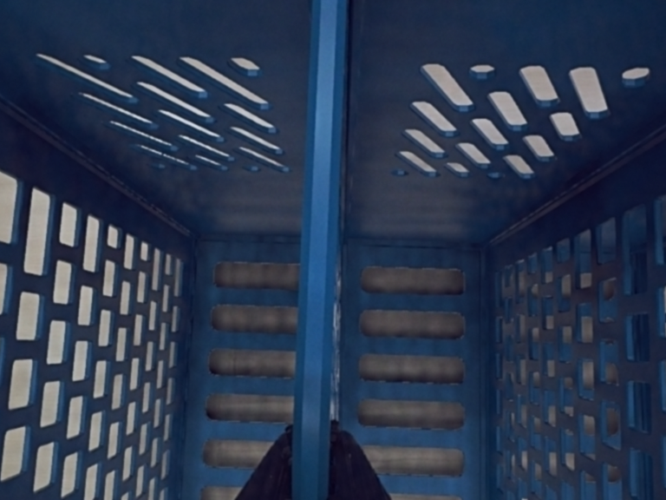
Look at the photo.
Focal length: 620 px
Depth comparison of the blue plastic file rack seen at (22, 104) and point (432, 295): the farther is point (432, 295).
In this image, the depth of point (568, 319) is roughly 21 centimeters.
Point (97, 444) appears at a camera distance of 34 centimeters.
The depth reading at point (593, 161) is 19 centimeters.
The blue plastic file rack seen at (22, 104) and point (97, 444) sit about 24 centimeters from each other.
